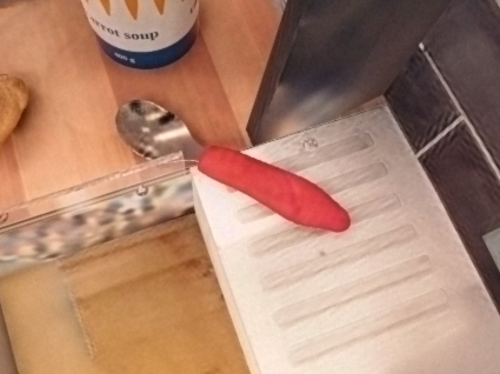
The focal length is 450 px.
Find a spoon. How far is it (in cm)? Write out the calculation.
Position in the image: (295, 199)
Opposite edges: (116, 114), (346, 229)
Size in pixels = √((346 − 116)² + (229 − 114)²) = 257 px
Physical size ≈ 13.2 cm
Distance from the camera = focal length × physical size / size in pixels = 450 × 13.2 / 257 = 23.1 cm
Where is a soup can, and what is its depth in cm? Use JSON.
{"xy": [127, 18], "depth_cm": 21.3}
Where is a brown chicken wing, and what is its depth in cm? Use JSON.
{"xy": [6, 101], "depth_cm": 22.7}
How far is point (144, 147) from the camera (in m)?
0.238
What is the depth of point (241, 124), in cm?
24.8
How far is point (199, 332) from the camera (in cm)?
31.0
